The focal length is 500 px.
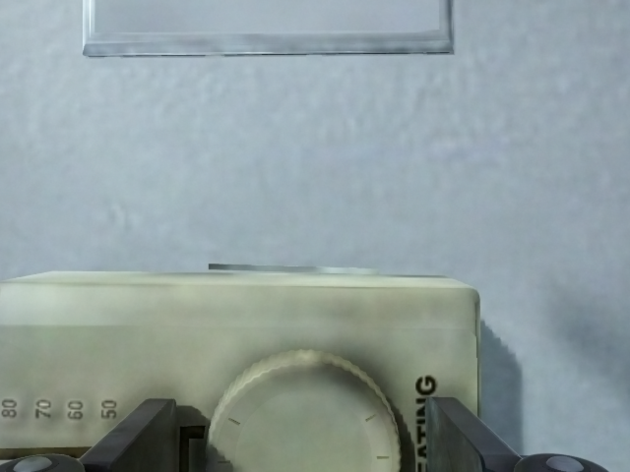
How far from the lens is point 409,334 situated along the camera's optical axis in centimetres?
11.1

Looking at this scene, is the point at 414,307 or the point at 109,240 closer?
the point at 414,307

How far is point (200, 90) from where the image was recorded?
0.154 meters

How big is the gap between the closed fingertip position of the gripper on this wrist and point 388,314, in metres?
0.034

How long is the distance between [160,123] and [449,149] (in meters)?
0.089

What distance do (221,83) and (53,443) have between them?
0.107 meters

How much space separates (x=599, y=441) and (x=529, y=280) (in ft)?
0.171

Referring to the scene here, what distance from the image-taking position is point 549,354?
0.153m

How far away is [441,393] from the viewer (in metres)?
0.111

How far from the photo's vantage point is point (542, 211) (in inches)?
6.09

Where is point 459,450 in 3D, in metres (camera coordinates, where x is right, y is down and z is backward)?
(0.024, 0.035, -0.083)

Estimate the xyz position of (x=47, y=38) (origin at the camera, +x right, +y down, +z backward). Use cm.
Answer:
(-8.2, -6.1, -15.3)

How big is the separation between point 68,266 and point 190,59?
0.073 meters

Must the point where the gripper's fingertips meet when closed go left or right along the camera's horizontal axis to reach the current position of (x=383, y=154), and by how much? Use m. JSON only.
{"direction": "right", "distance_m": 0.024}

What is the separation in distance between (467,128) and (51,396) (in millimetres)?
133

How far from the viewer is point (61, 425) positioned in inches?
4.28

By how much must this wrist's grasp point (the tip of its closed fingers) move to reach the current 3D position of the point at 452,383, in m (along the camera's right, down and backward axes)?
(0.033, -0.013, -0.001)

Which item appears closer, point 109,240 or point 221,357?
point 221,357

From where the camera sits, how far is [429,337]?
0.111 meters

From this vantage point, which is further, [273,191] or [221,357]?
[273,191]

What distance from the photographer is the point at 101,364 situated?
0.110m

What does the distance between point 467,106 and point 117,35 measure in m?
0.108

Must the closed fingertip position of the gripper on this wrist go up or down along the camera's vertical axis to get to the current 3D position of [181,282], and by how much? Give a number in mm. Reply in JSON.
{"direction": "up", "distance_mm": 35}

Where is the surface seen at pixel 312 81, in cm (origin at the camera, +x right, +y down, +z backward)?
(-0.1, -4.8, -15.5)

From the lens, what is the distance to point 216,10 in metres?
0.150
